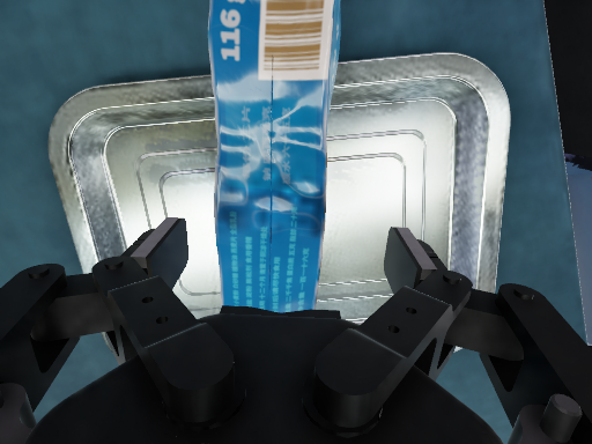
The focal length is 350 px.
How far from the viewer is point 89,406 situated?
0.063 metres

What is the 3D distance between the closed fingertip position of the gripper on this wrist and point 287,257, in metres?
0.015

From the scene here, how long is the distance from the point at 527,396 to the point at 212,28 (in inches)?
5.77

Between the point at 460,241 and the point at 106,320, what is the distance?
0.642 ft

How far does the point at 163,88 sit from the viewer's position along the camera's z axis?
0.181m

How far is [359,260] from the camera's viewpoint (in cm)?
22.8

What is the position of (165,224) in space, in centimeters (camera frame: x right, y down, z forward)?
(-5.0, 0.1, 13.6)

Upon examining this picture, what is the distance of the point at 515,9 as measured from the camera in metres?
0.188

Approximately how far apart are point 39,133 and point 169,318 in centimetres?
19.5

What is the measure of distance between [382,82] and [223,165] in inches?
3.67

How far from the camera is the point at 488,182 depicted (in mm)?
195

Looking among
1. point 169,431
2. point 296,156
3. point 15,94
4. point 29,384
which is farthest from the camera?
point 15,94

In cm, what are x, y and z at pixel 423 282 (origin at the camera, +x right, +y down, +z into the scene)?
(3.8, 1.8, 10.4)

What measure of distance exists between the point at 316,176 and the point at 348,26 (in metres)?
0.096

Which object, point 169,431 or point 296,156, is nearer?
point 169,431

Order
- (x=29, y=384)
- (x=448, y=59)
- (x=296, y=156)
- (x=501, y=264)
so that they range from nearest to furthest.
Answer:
1. (x=29, y=384)
2. (x=296, y=156)
3. (x=448, y=59)
4. (x=501, y=264)

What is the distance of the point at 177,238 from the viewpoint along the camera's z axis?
138 millimetres

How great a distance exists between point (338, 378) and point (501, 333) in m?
0.066

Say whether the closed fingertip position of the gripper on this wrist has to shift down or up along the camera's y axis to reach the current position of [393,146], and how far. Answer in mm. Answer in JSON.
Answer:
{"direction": "up", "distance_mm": 51}

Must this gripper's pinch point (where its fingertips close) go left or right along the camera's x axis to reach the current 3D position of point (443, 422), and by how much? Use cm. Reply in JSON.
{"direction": "right", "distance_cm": 3.0}

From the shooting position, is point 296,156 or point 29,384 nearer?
point 29,384

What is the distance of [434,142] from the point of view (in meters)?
0.207

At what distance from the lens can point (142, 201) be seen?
8.63 inches

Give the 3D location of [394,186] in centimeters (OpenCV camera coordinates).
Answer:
(6.0, -2.1, 21.4)

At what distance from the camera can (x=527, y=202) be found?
0.220 meters

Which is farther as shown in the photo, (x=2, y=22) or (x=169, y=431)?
(x=2, y=22)

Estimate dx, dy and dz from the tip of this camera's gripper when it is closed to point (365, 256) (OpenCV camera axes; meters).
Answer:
(0.049, 0.015, 0.071)
